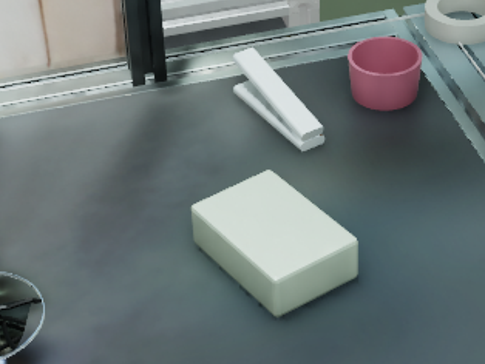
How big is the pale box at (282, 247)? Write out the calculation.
Physical span ≈ 10.5 cm
Opposite edges: (222, 191), (330, 291)
Span in the image = √((330 − 222)² + (291 − 191)²) = 147 px
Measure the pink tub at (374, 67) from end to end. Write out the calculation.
Physical span ≈ 5.5 cm
Opposite edges: (349, 74), (420, 74)
Span in the image = 420 − 349 = 71 px
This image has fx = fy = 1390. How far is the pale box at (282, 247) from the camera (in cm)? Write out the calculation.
Distance = focal length × physical span ÷ span in the image = 1390 × 10.5 ÷ 147 = 99.3 cm
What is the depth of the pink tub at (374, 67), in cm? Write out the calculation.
Distance = focal length × physical span ÷ span in the image = 1390 × 5.5 ÷ 71 = 107.7 cm
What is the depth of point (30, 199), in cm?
106.4
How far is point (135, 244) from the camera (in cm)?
100.7
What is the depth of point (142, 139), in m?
1.112
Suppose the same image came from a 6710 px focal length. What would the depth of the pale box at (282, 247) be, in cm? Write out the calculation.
Distance = focal length × physical span ÷ span in the image = 6710 × 10.5 ÷ 147 = 479.3 cm
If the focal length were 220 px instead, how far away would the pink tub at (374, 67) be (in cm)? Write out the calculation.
Distance = focal length × physical span ÷ span in the image = 220 × 5.5 ÷ 71 = 17.0 cm
